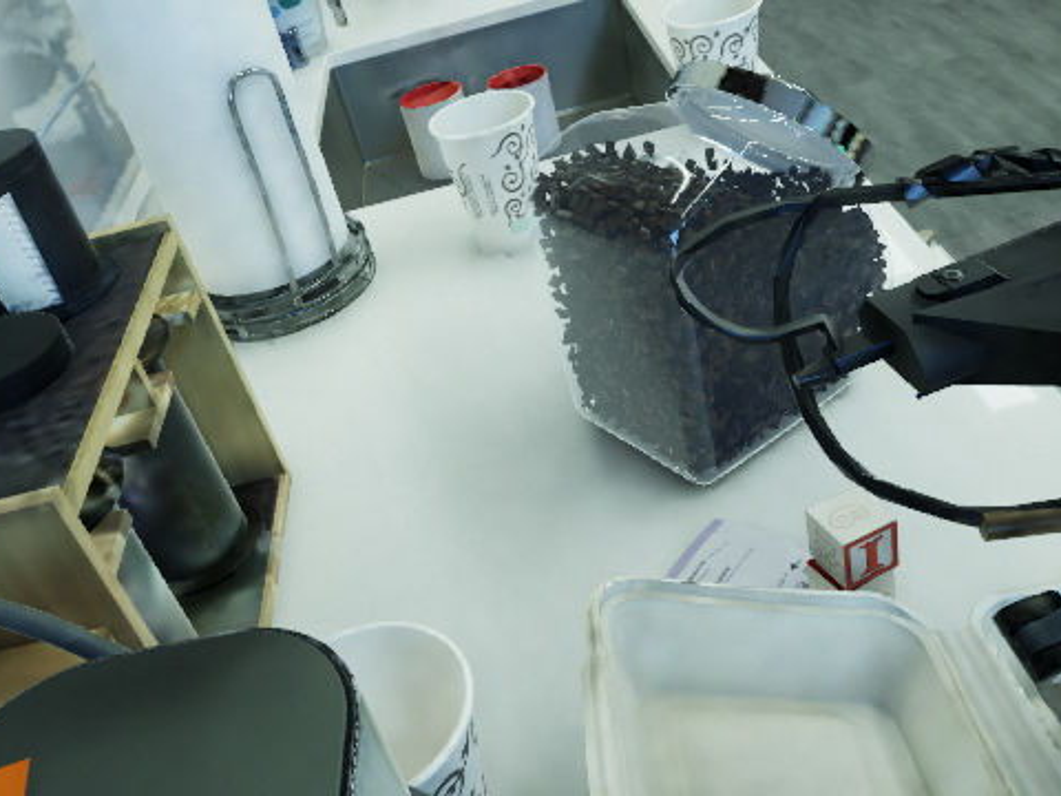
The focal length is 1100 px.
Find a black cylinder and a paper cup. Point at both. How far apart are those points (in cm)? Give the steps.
Black cylinder: pixel (3, 250), depth: about 53.8 cm
Paper cup: pixel (482, 142), depth: about 86.7 cm
Offset in the image plane: about 25.3 cm
Depth offset = 86.7 - 53.8 = 32.9 cm
Distance = sqrt(offset in the image plane^2 + depth offset^2) = sqrt(25.3^2 + 32.9^2) = 41.5 cm
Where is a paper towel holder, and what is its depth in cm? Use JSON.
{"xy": [350, 250], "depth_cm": 93.5}
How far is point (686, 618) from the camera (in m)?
0.476
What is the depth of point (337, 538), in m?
0.683
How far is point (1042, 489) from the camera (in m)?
0.583
